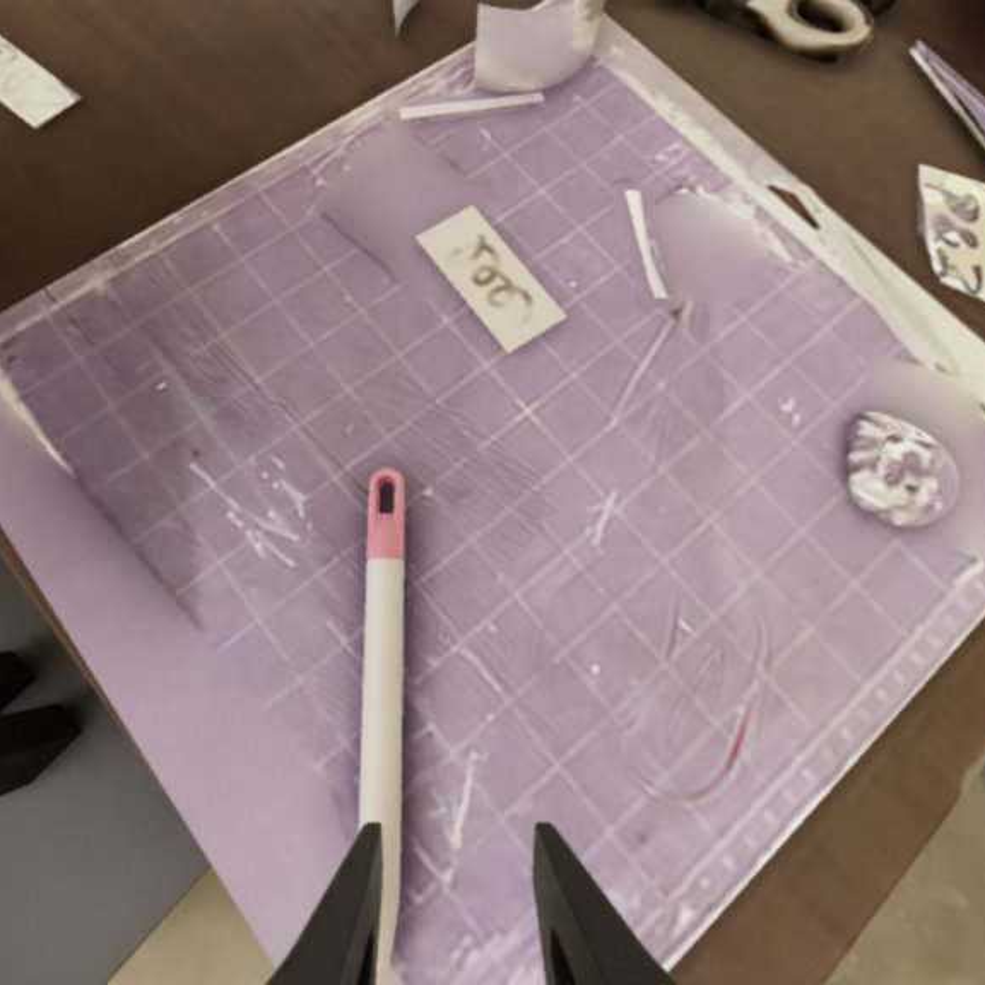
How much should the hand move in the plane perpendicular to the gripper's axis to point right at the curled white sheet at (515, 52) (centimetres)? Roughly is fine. Right: 3 cm; up: 23 cm
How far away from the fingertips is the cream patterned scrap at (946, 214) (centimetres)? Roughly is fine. 33 cm
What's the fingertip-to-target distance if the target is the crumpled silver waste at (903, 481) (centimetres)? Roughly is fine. 20 cm
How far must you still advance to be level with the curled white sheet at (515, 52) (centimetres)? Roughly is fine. 18 cm
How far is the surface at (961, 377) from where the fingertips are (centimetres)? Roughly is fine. 27 cm
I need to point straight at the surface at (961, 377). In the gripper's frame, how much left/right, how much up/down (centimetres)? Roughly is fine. Right: 21 cm; up: 9 cm
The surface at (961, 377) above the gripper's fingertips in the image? Yes
